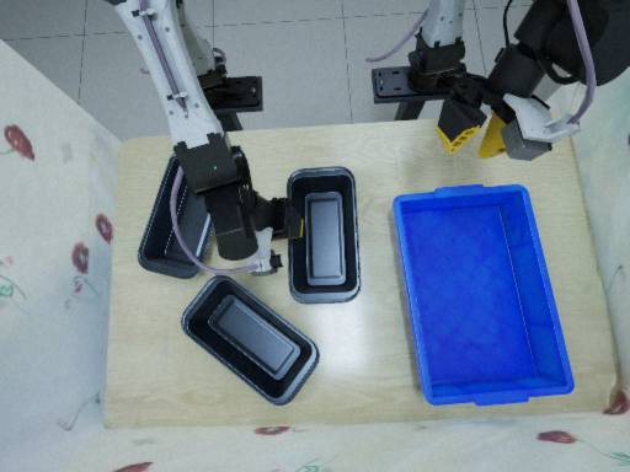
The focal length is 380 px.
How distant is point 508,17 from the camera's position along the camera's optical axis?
5.688 ft

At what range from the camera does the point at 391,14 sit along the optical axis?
1.752 m

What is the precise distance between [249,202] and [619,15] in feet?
1.544

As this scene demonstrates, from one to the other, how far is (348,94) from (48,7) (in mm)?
1481

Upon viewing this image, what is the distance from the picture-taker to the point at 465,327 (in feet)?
2.435

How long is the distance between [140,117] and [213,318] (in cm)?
127.3

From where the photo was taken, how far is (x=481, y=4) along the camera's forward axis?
1.752 m

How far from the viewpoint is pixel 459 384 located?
0.714 metres

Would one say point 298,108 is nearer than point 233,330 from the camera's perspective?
No

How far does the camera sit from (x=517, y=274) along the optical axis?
0.750 meters

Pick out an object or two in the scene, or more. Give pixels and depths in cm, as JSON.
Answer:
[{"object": "black cake pan", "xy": [311, 273], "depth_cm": 74.6}, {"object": "blue plastic box", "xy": [505, 306], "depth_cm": 74.8}]

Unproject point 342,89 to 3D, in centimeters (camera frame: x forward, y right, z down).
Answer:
(168.0, 12.2, -64.5)

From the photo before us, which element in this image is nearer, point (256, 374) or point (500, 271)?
point (256, 374)

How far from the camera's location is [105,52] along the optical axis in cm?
174.7

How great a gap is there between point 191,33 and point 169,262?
0.411 metres

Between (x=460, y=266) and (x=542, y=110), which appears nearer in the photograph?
(x=542, y=110)

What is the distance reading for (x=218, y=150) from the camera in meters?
0.498

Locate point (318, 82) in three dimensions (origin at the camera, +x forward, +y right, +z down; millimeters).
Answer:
(1689, 14, -676)
